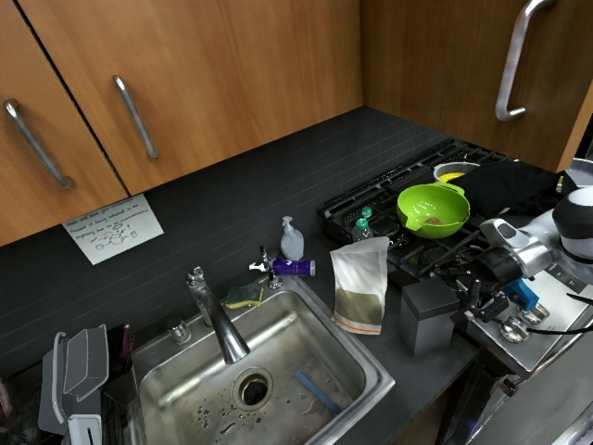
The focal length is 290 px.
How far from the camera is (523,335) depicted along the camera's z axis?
1.907 ft

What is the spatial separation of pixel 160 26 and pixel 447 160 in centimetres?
116.2

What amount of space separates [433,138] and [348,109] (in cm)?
84.5

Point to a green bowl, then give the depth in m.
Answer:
(453, 213), 0.847 m

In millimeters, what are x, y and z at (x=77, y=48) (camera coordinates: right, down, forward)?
(-249, -197, 328)

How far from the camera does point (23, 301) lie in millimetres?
669

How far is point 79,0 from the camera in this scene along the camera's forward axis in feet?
1.028

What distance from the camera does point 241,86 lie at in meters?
0.442

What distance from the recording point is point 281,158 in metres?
0.879

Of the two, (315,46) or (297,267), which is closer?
(315,46)

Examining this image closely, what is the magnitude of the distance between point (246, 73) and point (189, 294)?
2.302ft

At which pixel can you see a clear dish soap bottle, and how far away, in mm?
[358, 231], 748 mm

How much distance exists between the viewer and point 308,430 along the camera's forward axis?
2.288 feet

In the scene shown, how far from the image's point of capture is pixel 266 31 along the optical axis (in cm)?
42.8

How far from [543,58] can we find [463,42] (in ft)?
0.318

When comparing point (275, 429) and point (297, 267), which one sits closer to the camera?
point (275, 429)

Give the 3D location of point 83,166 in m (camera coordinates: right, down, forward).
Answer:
(-0.277, -0.073, 0.377)

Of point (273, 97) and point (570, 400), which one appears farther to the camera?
point (570, 400)

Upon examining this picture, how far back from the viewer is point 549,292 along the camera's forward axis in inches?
26.48
